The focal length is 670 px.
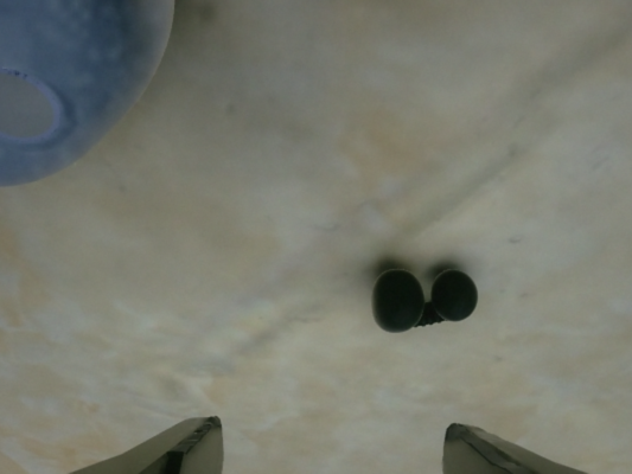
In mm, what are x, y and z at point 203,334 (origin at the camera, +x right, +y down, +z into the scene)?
(-34, 29, 203)

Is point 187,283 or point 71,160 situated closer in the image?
point 71,160

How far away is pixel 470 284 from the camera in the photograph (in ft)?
0.555

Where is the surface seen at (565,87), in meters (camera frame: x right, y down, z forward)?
(0.050, -0.030, 0.135)

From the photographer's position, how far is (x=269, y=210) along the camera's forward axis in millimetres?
163

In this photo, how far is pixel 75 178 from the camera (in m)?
0.158

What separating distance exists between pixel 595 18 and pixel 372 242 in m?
0.072

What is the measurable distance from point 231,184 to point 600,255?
9.4 centimetres

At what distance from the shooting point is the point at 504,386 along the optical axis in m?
0.218

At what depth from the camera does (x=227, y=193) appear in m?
0.160

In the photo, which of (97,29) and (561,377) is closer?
(97,29)

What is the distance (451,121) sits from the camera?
0.466 ft

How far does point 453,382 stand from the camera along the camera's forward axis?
0.712ft

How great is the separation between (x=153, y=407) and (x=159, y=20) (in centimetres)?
16.5

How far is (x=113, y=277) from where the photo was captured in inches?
7.27

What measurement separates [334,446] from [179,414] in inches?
2.33

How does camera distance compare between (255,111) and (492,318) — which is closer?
(255,111)
